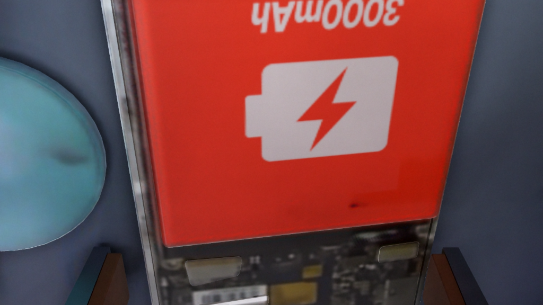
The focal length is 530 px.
Input: What is the full left/right, up/down, forward/back move of the jaws toward the surface at 502,23?
Output: Right 49 mm, up 57 mm and forward 18 mm
Input: State the lateral offset of the surface at 511,21 with respect to the gripper tips.
Output: Right 51 mm
Input: Ignoring left-right and up-down, how far ahead of the fingers along the approach axis is the surface at 511,21?
Output: Roughly 18 mm
